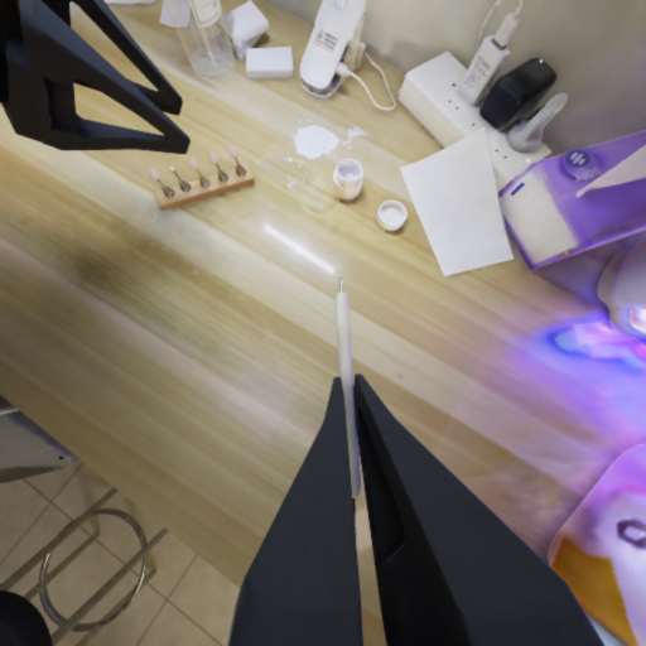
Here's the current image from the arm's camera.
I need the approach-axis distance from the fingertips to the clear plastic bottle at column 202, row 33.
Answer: 11.8 inches
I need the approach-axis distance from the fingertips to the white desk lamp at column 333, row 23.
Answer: 12.9 inches
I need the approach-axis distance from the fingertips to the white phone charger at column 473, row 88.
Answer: 10.7 inches
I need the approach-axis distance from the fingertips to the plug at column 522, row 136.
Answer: 9.0 inches
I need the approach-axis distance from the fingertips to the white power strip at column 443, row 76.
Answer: 12.1 inches
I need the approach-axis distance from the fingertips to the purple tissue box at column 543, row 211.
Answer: 6.6 inches
